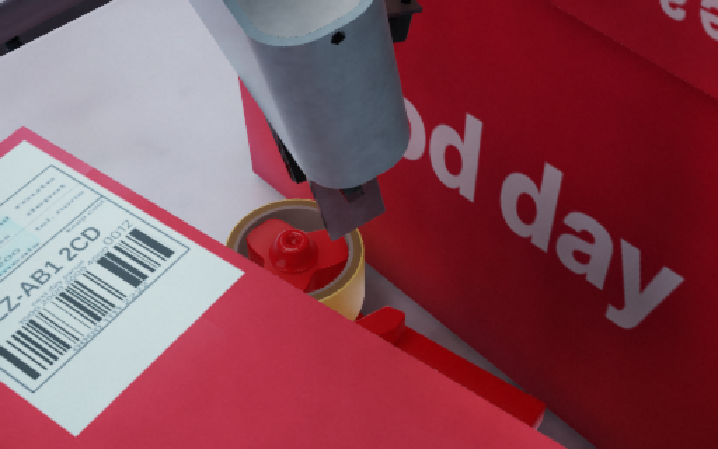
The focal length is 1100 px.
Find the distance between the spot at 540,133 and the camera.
53.0 cm.

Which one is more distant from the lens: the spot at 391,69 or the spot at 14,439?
The spot at 14,439.

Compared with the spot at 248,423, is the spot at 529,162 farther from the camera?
Yes.

